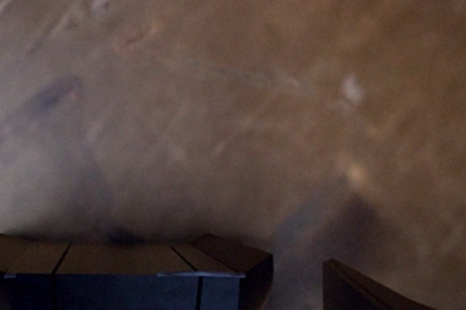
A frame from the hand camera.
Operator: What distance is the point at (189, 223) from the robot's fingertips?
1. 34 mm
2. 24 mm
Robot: 1
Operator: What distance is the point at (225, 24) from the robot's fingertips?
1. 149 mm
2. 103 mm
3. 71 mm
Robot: 3
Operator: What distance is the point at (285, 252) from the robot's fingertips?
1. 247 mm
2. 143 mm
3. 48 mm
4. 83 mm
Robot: 3
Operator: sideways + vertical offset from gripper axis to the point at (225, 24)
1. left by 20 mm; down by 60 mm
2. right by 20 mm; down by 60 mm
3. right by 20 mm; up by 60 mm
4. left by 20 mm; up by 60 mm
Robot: 3
